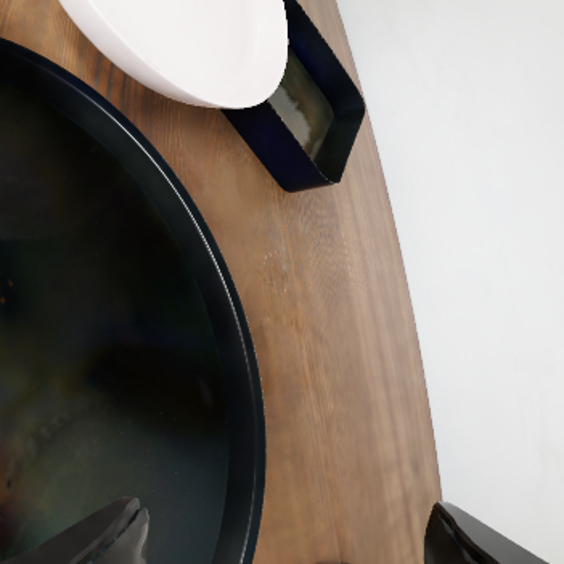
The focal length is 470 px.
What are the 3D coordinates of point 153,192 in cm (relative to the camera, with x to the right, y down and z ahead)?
(-7.5, -5.3, 26.7)

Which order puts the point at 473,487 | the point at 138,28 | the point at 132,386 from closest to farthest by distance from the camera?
1. the point at 138,28
2. the point at 132,386
3. the point at 473,487

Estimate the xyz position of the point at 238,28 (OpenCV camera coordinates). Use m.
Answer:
(-0.027, -0.154, 0.258)

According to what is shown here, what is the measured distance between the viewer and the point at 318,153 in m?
0.443

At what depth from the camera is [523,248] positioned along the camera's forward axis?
48.1 centimetres

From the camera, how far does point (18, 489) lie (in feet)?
0.556

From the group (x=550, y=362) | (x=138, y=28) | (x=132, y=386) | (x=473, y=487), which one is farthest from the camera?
(x=473, y=487)

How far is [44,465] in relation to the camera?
183 mm

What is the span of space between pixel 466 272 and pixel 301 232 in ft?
0.760

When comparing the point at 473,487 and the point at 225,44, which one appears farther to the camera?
the point at 473,487

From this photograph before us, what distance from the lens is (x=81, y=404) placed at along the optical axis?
0.666ft

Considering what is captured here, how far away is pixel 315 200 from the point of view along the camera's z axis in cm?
43.8

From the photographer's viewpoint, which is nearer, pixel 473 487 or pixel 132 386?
pixel 132 386

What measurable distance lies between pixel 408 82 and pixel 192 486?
21.98 inches

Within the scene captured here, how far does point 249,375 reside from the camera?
275mm

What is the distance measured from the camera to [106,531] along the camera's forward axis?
0.226 feet

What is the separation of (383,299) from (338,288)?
91 millimetres

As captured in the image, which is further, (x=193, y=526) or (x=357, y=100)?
(x=357, y=100)

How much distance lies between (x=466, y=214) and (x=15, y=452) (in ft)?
1.672

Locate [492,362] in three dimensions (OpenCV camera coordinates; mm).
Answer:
(238, 88, 492)

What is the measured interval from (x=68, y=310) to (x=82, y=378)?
0.108 feet

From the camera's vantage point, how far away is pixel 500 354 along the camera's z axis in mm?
487

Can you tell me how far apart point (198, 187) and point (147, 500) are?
8.00 inches
